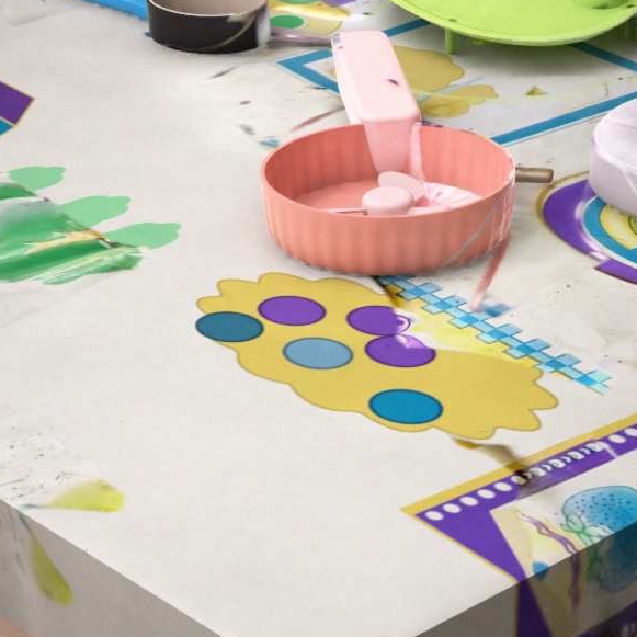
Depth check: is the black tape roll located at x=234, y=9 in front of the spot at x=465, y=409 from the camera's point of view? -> nope
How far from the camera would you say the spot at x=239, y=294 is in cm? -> 103.4
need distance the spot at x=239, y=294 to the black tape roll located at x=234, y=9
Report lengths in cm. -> 32.0
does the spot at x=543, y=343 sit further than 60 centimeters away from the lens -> yep
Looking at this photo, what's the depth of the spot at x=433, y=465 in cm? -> 90.4
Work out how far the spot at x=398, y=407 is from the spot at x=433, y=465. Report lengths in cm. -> 4.5
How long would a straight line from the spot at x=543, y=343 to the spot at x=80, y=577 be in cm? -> 21.9
